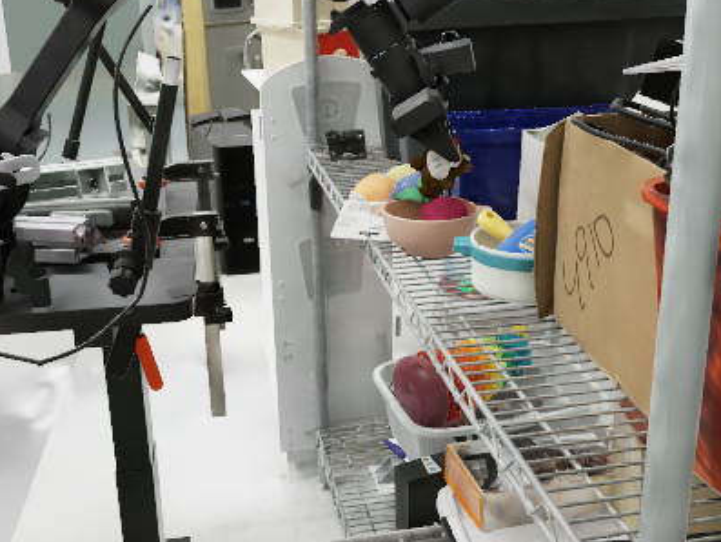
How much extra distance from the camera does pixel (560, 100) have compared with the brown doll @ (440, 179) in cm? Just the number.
28.2

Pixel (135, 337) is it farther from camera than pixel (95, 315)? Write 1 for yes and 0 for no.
1

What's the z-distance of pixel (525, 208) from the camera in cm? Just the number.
124.1

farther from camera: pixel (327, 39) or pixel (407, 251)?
pixel (327, 39)

